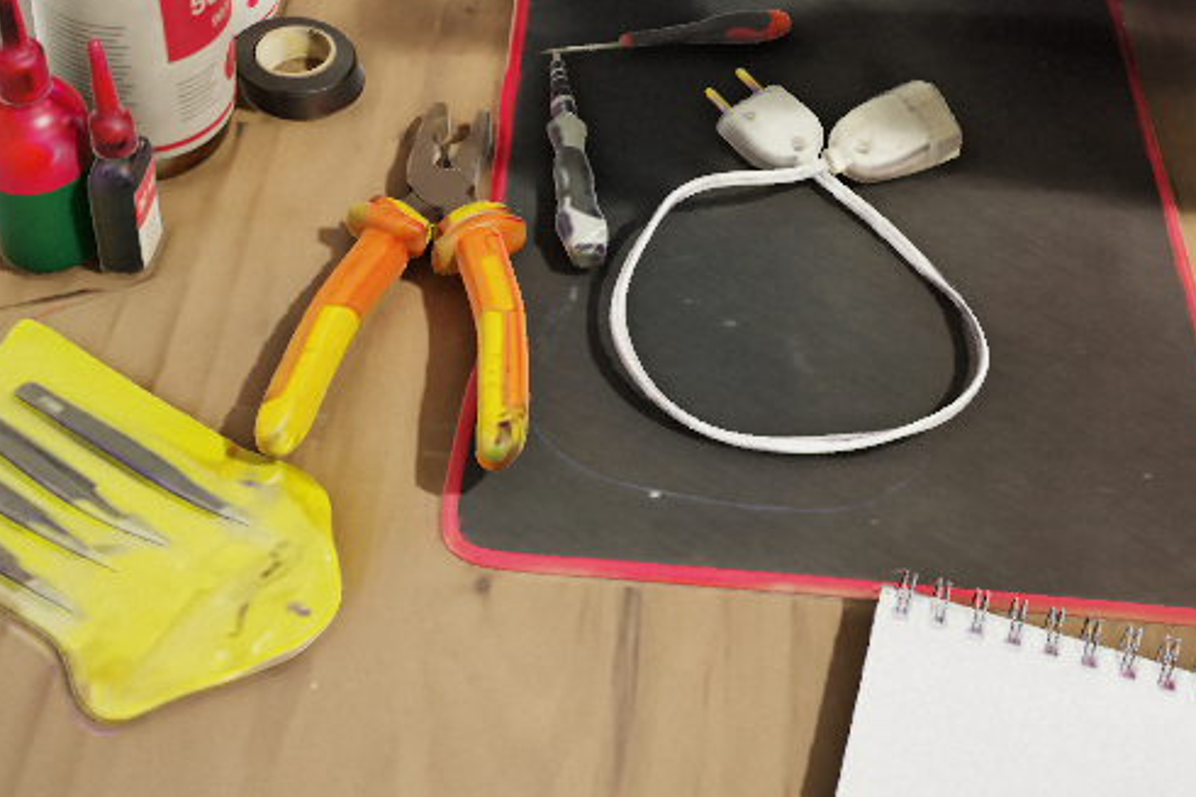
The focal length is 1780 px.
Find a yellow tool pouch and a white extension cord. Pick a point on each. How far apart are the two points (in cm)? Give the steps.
Yellow tool pouch: at (127, 503), depth ≈ 64.2 cm
White extension cord: at (778, 120), depth ≈ 79.7 cm
Gap across the image ≈ 29.0 cm
Depth gap = 79.7 - 64.2 = 15.5 cm
Total distance = √(gap across the image² + depth gap²) = √(29.0² + 15.5²) = 32.9 cm
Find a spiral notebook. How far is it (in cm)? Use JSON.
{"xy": [921, 681], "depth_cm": 59.5}
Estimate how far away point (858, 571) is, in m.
0.642
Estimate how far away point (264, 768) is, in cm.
57.6
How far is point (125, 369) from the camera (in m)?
0.694
